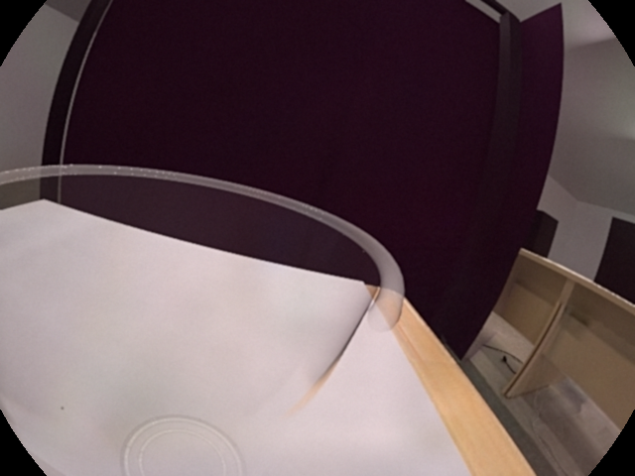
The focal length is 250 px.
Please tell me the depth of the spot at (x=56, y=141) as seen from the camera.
It's roughly 30.5 inches from the lens.

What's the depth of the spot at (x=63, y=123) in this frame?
Its depth is about 30.8 inches.

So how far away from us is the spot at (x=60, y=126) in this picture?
Close to 30.2 inches.

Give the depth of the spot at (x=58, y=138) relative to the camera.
Around 30.8 inches.

